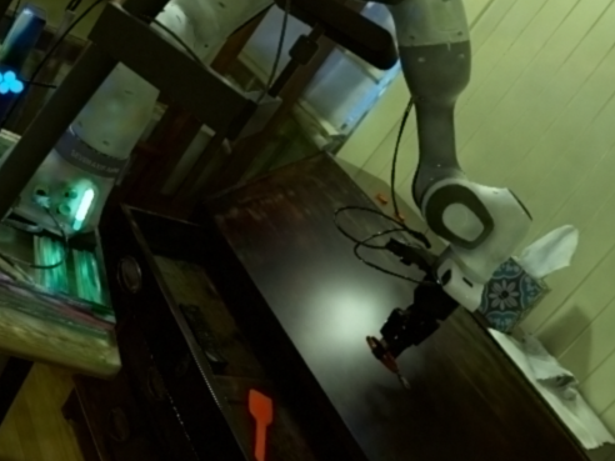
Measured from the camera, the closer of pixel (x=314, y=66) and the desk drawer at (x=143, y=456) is the desk drawer at (x=143, y=456).
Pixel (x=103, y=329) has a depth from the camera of 3.0 ft.
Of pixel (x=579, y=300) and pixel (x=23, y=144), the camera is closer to pixel (x=23, y=144).
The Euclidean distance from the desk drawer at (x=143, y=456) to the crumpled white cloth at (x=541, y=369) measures 3.1 ft.
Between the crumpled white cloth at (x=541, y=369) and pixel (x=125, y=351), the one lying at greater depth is pixel (x=125, y=351).
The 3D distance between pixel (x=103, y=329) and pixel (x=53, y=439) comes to 3.2 ft.
